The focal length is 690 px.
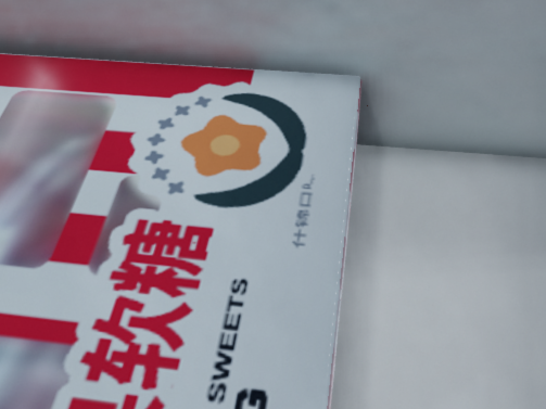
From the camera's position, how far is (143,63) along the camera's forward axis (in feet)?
0.562

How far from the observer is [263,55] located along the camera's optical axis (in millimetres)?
167

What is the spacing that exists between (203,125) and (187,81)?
1.6cm

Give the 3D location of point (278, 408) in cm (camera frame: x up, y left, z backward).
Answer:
(-3.3, -0.1, -11.2)

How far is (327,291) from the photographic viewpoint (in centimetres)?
12.6

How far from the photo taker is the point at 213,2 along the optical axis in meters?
0.158

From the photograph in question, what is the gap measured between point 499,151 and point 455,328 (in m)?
0.053

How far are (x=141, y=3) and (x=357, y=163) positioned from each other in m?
0.066

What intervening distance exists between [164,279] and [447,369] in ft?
0.195

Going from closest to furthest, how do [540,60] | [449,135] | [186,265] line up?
[186,265]
[540,60]
[449,135]

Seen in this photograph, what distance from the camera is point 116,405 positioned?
0.372ft

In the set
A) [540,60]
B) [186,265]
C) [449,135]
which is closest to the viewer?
[186,265]

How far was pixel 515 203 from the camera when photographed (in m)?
0.166

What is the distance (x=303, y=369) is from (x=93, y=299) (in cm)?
4.1

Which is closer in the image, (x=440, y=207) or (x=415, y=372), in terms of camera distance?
(x=415, y=372)

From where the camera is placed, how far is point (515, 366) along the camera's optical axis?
139 millimetres

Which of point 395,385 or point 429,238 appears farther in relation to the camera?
point 429,238

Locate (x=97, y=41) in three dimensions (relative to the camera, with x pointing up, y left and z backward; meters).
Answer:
(0.041, 0.044, -0.173)

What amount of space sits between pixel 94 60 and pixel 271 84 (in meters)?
0.046

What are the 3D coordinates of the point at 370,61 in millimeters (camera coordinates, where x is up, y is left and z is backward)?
(33, -23, -162)

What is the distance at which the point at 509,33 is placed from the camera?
0.149 metres

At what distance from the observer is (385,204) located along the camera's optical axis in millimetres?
169

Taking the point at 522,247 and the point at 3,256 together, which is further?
the point at 522,247
